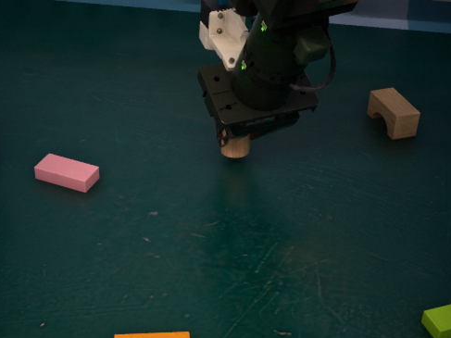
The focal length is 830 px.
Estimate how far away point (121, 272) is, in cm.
72.1
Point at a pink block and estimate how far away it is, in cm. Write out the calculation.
Location: (71, 171)
Opposite edges: (37, 164), (96, 180)
Span in pixels = √((96 - 37)² + (180 - 164)²) = 61 px
Actual span ≈ 6.1 cm
Depth = focal length × actual span / span in pixels = 830 × 6.1 / 61 = 83.0 cm
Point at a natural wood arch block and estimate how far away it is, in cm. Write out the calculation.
Location: (398, 112)
Opposite edges: (370, 90), (415, 136)
Span in pixels = √((415 - 370)² + (136 - 90)²) = 64 px
Actual span ≈ 7.1 cm
Depth = focal length × actual span / span in pixels = 830 × 7.1 / 64 = 92.1 cm
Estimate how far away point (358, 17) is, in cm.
113.3
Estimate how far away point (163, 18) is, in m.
1.143
